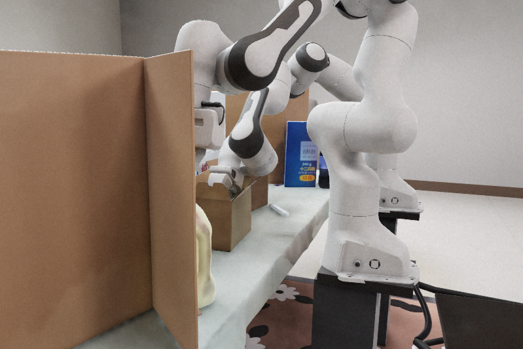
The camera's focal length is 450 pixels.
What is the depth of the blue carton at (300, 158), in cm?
197.0
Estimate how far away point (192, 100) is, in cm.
62.6
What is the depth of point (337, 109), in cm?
100.3
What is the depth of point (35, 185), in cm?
68.3
